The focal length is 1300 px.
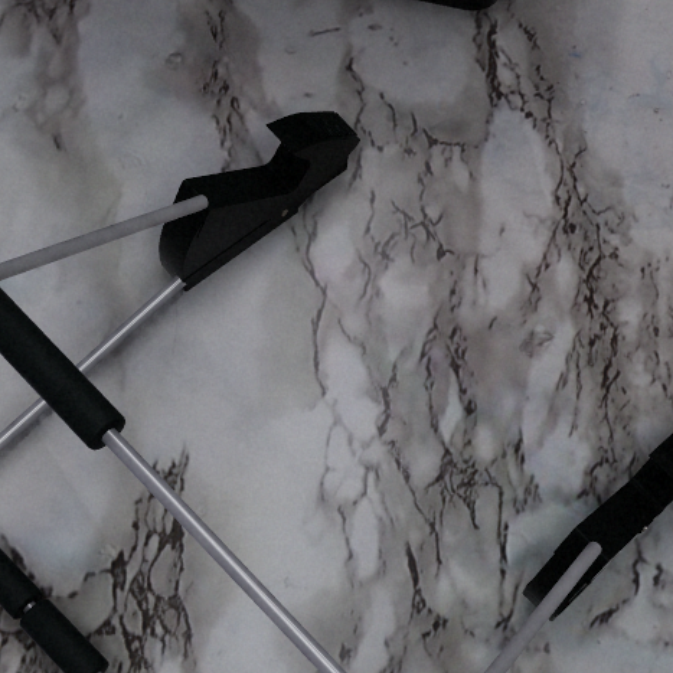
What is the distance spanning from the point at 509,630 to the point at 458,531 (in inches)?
1.32

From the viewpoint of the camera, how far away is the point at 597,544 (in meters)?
0.34

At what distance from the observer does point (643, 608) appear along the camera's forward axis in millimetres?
378

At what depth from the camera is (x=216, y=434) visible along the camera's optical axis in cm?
39.9

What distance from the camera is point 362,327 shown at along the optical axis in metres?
0.41

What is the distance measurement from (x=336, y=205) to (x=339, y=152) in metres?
0.02

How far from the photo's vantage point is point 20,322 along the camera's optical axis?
31.4cm

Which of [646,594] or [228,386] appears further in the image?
[228,386]

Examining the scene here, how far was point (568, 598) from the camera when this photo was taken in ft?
1.17

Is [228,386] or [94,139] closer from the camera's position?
[228,386]

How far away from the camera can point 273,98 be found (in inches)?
17.66

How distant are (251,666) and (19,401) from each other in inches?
4.29

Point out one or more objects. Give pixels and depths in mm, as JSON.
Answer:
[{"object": "wire stand", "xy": [192, 226], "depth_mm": 393}]

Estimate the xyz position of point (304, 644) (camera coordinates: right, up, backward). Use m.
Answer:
(-0.007, -0.068, -0.284)

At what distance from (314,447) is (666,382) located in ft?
0.37

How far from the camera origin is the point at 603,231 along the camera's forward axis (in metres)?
0.43

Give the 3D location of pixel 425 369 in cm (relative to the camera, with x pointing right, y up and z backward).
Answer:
(2.8, -1.1, -40.9)
